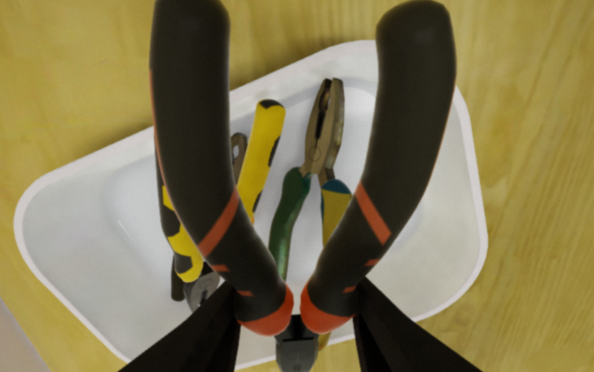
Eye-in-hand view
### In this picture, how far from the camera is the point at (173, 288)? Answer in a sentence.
The point at (173, 288) lies at roughly 21.3 cm from the camera.

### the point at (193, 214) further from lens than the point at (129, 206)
No.

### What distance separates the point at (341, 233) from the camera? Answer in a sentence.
The distance between the lens and the point at (341, 233) is 7.7 cm.

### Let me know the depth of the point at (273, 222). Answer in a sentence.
The point at (273, 222) lies at roughly 19.1 cm from the camera.

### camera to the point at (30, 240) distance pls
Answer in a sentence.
From the lens, the point at (30, 240) is about 15.4 cm away.

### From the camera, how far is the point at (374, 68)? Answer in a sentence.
The camera is separated from the point at (374, 68) by 14.1 cm.

